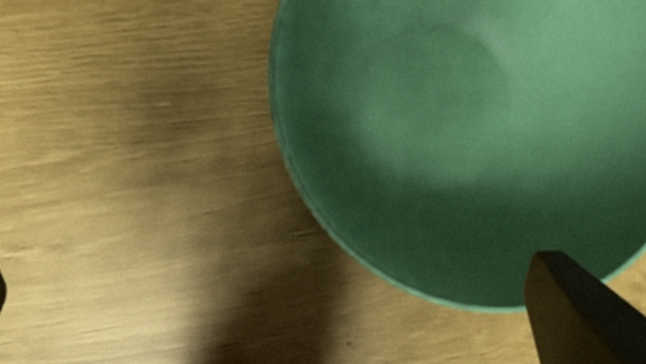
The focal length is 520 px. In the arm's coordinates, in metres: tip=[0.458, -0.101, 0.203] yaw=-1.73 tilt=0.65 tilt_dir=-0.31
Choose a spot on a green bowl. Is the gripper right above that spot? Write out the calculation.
Green bowl: at (414, 146)
Going straight down, the gripper lands at: (264, 214)
Error right in the image: about 0.065 m
Error up in the image: about 0.030 m
Image right, in the arm's axes = (cos(yaw), sin(yaw)) = (cos(-1.73), sin(-1.73)) = (-0.159, -0.987)
Image up, in the arm's axes = (-sin(yaw), cos(yaw)) = (0.987, -0.159)
Move = error right * image right + error up * image up = 0.065 * (-0.159, -0.987) + 0.030 * (0.987, -0.159) = (0.019, -0.069) m
New position = tip + move = (0.458, -0.101) + (0.019, -0.069) = (0.477, -0.170) m
Distance to move = sqrt(0.019^2 + (-0.069)^2) = 0.072 m
Lined up (within 0.02 m)? 0.072 >= 0.02, so no
